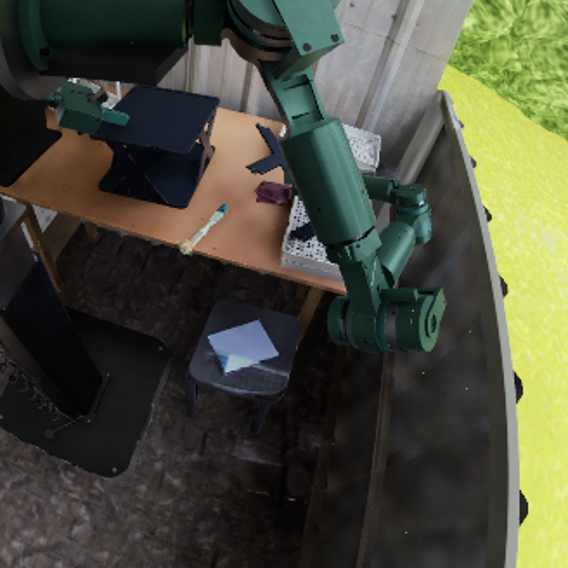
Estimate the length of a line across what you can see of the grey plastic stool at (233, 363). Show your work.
Physical span: about 29.2 cm
Edges: (192, 353), (288, 378)
Apparent span = sqrt((288 - 192)^2 + (378 - 353)^2) = 99 px
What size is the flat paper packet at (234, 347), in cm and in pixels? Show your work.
Physical span: about 16.5 cm
Edges: (216, 354), (268, 337)
Apparent span = sqrt((268 - 216)^2 + (354 - 337)^2) = 55 px
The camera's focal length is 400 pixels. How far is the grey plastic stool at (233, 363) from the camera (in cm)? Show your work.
Distance from the camera = focal length * physical span / apparent span = 400 * 29.2 / 99 = 118.0 cm
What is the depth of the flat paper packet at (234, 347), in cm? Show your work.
Distance from the camera = focal length * physical span / apparent span = 400 * 16.5 / 55 = 120.0 cm
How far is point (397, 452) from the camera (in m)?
0.860
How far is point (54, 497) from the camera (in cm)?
108.9
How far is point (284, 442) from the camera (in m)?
1.415
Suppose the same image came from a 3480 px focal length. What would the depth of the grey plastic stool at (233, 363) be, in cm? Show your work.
Distance from the camera = focal length * physical span / apparent span = 3480 * 29.2 / 99 = 1026.4 cm
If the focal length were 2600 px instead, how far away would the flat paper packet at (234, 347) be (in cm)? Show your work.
Distance from the camera = focal length * physical span / apparent span = 2600 * 16.5 / 55 = 780.0 cm
